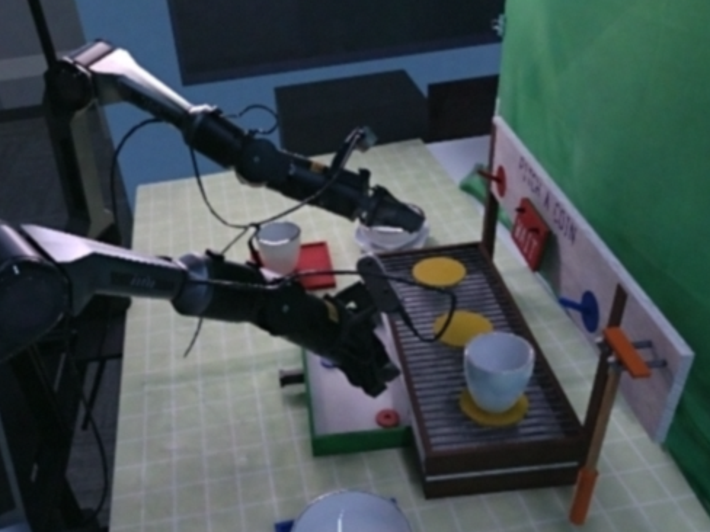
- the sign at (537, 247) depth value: 83.0cm
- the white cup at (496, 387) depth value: 74.8cm
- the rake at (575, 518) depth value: 70.9cm
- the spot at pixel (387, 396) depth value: 91.4cm
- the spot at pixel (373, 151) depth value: 161.0cm
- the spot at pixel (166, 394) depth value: 94.0cm
